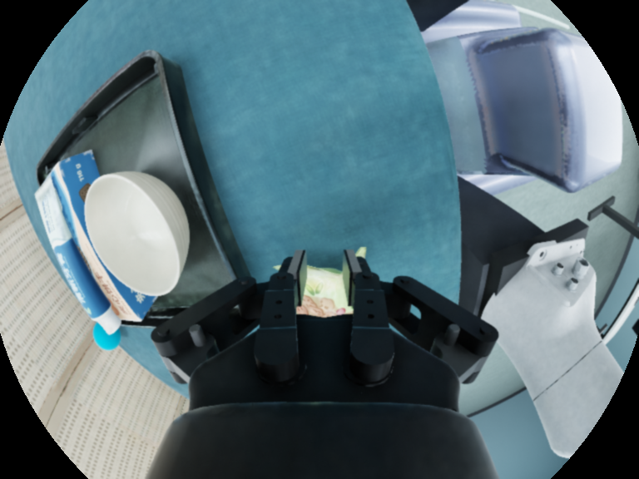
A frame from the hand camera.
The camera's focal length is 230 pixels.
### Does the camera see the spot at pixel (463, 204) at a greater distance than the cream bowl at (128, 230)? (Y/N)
Y

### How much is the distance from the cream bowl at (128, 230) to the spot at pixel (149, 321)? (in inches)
5.9

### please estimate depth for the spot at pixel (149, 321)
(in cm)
25.2

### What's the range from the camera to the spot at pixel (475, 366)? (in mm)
62

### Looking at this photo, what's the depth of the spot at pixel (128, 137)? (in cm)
15.4

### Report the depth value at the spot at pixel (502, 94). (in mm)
201

